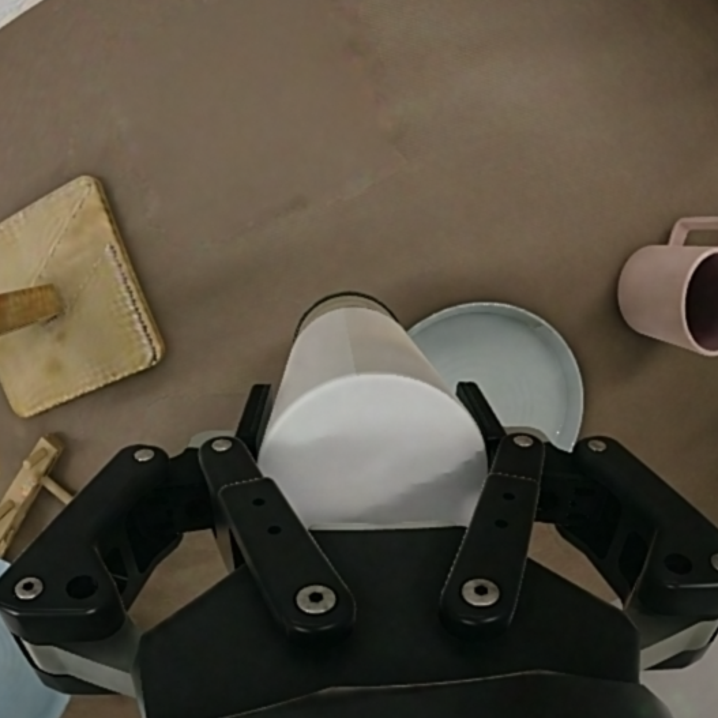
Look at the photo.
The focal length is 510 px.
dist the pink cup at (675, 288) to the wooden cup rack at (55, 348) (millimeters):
480
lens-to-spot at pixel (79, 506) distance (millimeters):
92
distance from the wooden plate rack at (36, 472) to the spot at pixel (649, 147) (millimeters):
607
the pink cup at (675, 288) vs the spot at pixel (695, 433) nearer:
pink cup at (675, 288)
